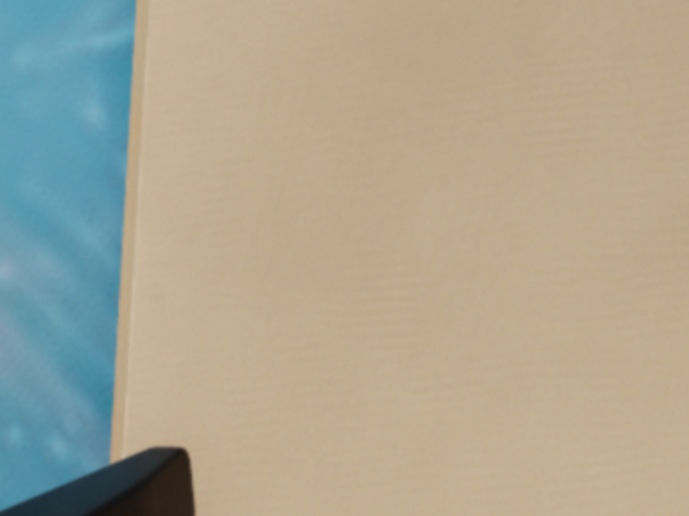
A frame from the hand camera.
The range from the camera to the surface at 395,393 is 5.4 inches.
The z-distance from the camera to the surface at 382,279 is 5.5 inches.
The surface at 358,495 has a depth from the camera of 5.3 inches.
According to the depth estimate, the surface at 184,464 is 4.2 inches from the camera.
